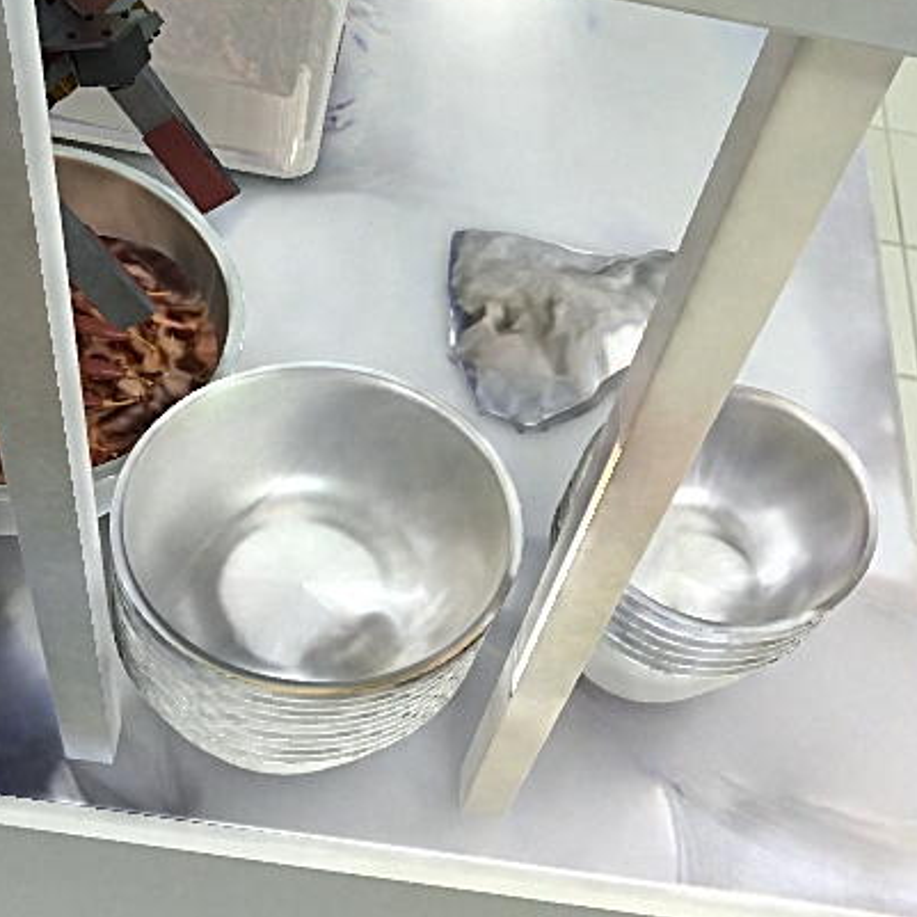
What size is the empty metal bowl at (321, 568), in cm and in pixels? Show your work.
Actual size ~ 16.9 cm
Edge pixels: (110, 528), (523, 528)
Size in pixels = 523 - 110 = 413 px
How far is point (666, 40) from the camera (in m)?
0.99
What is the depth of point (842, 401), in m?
0.82
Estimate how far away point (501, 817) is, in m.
0.64
